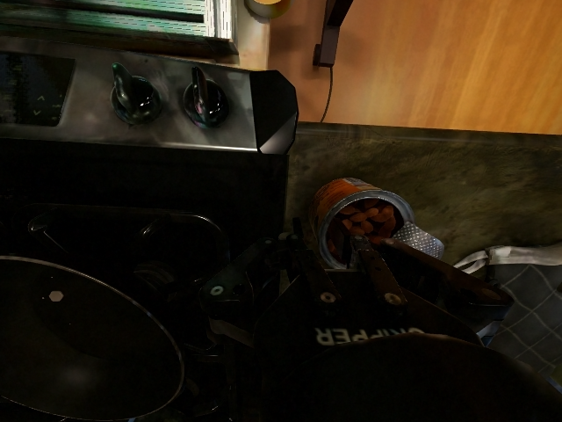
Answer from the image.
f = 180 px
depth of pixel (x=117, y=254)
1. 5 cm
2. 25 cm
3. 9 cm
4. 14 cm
2.
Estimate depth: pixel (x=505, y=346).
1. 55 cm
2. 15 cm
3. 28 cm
3.
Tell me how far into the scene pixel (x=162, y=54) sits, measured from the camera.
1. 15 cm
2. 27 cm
2.
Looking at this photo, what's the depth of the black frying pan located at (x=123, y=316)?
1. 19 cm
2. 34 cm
1.
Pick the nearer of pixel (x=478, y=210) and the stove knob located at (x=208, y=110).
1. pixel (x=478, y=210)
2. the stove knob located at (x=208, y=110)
2.
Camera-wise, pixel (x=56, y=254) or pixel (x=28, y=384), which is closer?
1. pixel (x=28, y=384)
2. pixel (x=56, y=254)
2.
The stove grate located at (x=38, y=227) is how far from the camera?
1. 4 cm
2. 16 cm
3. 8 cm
2.
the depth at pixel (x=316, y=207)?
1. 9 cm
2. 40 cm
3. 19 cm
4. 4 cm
3.
